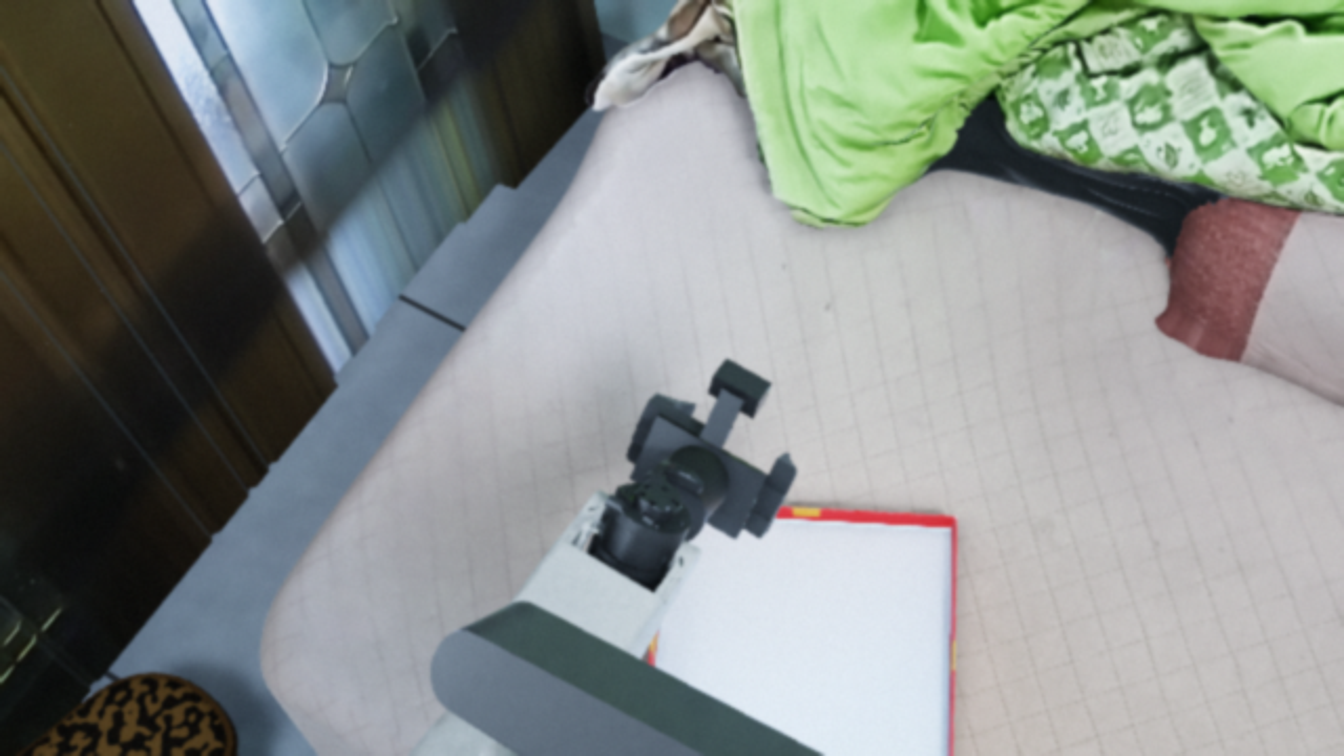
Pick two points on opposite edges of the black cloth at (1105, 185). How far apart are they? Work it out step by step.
Actual size ~ 23.7 cm
Endpoints: (957, 138), (1188, 212)
Apparent size = sqrt((1188 - 957)**2 + (212 - 138)**2) = 243 px
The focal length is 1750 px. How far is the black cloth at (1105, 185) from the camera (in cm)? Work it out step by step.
Depth = focal length * actual size / apparent size = 1750 * 23.7 / 243 = 170.7 cm
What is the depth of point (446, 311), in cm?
228.6
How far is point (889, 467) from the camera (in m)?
1.671
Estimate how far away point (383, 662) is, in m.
1.607
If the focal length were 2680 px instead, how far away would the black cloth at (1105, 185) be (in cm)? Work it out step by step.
Depth = focal length * actual size / apparent size = 2680 * 23.7 / 243 = 261.4 cm
